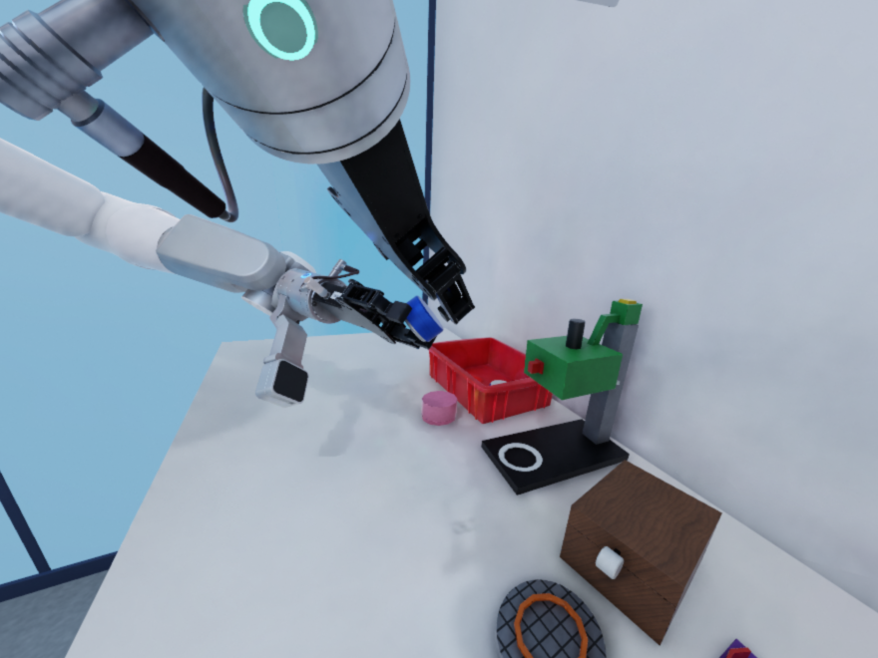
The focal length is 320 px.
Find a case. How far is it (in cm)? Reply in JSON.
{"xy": [632, 549], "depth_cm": 26.1}
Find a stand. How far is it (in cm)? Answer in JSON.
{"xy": [577, 444], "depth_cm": 49.3}
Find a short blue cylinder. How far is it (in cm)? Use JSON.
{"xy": [425, 316], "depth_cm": 30.0}
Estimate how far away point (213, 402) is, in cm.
53.4
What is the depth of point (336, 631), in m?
0.248
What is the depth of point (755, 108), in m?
0.340
